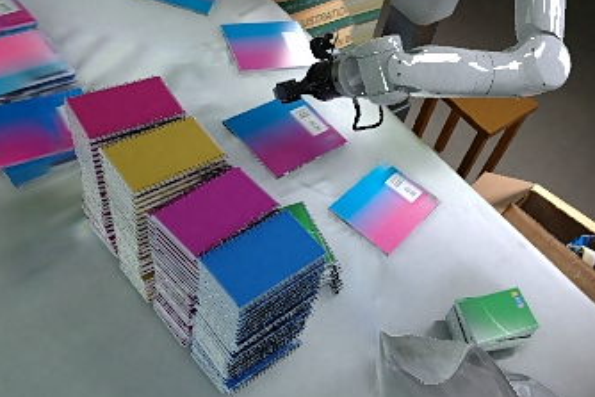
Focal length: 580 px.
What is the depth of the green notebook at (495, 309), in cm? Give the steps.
Physical span ≈ 8.2 cm
Edges: (491, 294), (504, 338)
Span in the image = √((504 - 491)² + (338 - 294)²) = 46 px
Distance = focal length · physical span / span in the image = 580 · 8.2 / 46 = 103.4 cm
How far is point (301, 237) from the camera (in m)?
0.717
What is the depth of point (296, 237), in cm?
71.4
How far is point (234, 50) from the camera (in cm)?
132.7
